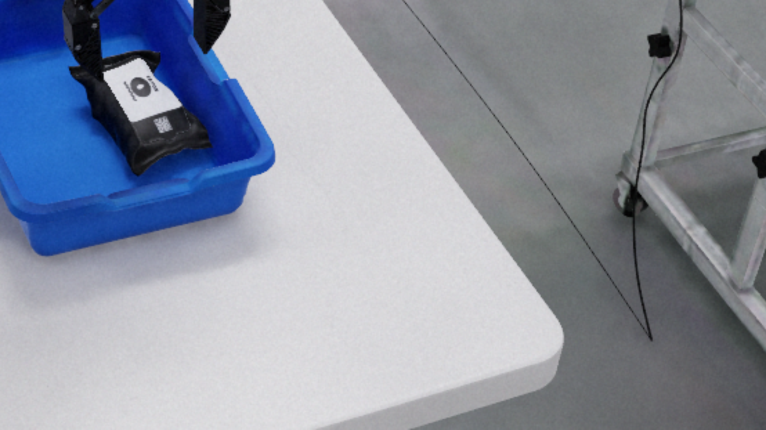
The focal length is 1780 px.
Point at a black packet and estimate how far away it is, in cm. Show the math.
Position in the image: (140, 122)
Endpoints: (105, 128), (169, 89)
Span in pixels = sqrt((169 - 105)**2 + (128 - 89)**2) = 75 px
Real span ~ 7.0 cm
Depth = focal length * real span / span in pixels = 1780 * 7.0 / 75 = 166.1 cm
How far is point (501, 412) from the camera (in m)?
2.403
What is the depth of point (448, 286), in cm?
152.4
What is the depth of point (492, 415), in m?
2.399
